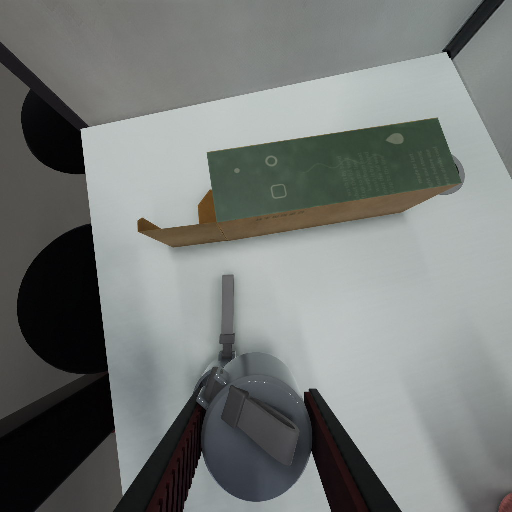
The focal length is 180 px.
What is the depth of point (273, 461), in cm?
8.2
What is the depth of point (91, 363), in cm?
47.6
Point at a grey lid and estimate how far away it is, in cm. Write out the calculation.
Position in the image: (274, 419)
Edge pixels: (201, 445), (307, 410)
Size in pixels = √((307 - 201)² + (445 - 410)²) = 112 px
Physical size ≈ 5.1 cm
Depth = focal length · physical size / size in pixels = 180 · 5.1 / 112 = 8.2 cm
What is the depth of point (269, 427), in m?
0.075
